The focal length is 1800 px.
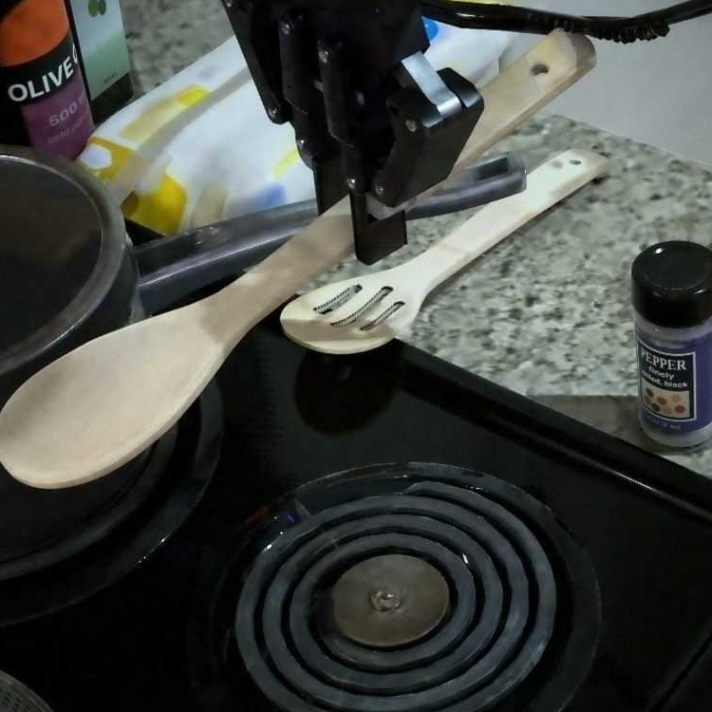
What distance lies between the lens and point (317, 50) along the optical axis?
0.672 meters

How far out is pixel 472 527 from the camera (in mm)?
831

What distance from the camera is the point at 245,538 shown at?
84.7 centimetres

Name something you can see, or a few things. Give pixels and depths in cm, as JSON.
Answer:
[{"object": "slotted wooden spoon", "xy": [298, 327], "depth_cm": 91.8}]

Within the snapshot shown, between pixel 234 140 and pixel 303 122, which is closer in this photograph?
pixel 303 122

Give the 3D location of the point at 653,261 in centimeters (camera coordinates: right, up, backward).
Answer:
(14.6, 4.6, -88.5)

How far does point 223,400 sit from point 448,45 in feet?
1.106

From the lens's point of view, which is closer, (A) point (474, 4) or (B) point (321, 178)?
(B) point (321, 178)

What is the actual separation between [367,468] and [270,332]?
121 mm

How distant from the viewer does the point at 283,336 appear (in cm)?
95.8

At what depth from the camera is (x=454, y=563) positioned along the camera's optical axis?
814 millimetres

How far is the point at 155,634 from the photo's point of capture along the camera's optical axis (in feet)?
2.683

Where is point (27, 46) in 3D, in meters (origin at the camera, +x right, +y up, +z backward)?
(-0.195, 0.184, -1.065)

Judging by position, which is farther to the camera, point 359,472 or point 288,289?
point 359,472

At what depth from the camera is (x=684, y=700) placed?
0.750m

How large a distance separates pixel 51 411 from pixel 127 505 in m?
0.180

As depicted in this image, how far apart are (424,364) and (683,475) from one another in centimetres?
15.0

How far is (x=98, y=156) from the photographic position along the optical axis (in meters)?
1.094
